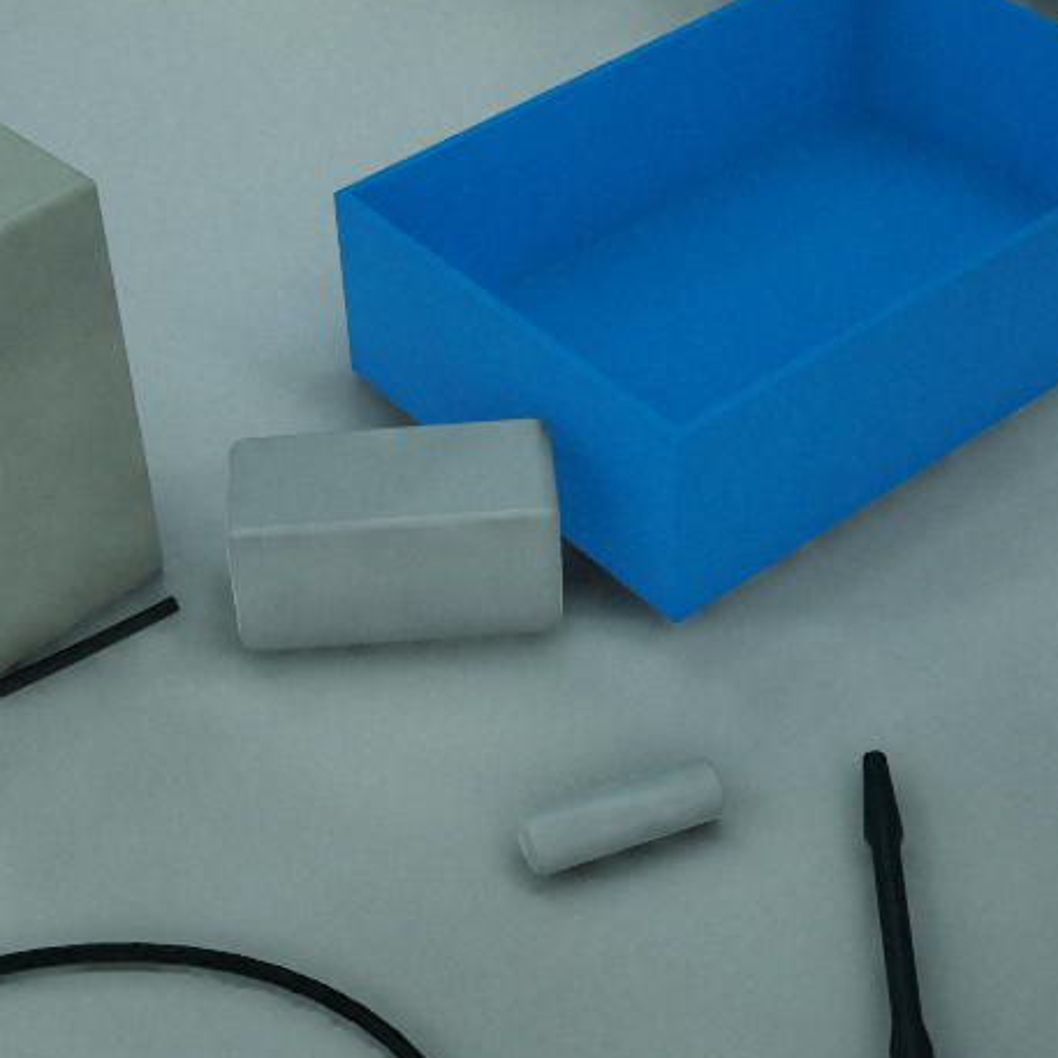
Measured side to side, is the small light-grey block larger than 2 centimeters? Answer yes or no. Yes
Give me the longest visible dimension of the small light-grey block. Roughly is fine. 9 centimeters
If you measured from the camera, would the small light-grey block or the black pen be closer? The black pen
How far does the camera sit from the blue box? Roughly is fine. 76 centimeters
